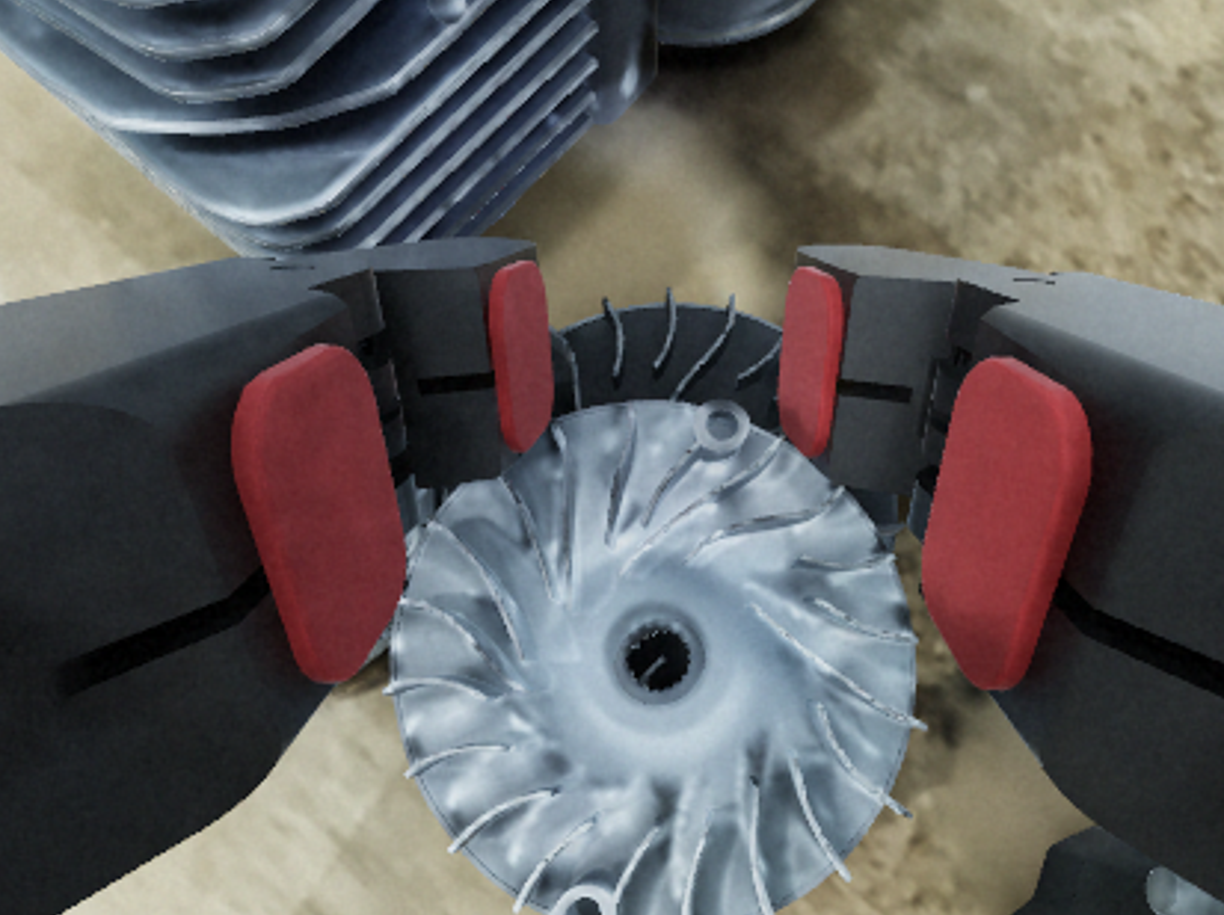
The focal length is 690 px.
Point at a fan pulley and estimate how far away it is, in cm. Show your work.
Position in the image: (567, 729)
Endpoints: (448, 834), (872, 524)
Span in the image = sqrt((872 - 448)**2 + (834 - 524)**2) = 525 px
Real span ~ 12.2 cm
Distance = focal length * real span / span in the image = 690 * 12.2 / 525 = 16.0 cm
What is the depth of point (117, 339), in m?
0.061
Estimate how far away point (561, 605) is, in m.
0.168
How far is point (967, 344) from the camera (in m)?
0.100
